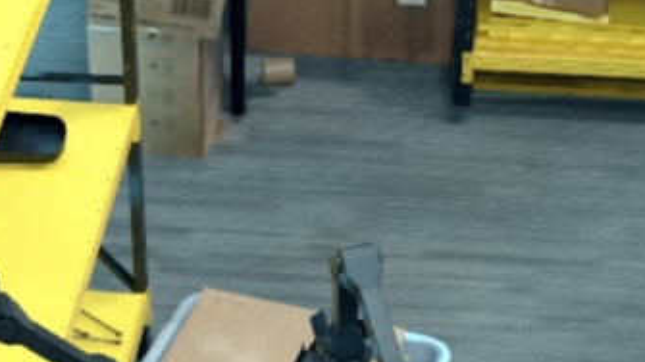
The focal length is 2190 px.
Q: I want to know how far the surface at (62, 359) is from the camera.
A: around 373cm
Q: Let me check the distance from the surface at (214, 310) to the surface at (230, 324).
A: around 6cm
Q: What is the depth value of the surface at (230, 324)?
A: around 455cm
Q: How far off is the surface at (214, 310) from whoever took this picture?
A: around 459cm
Q: i need the depth for the surface at (436, 359)
A: around 460cm
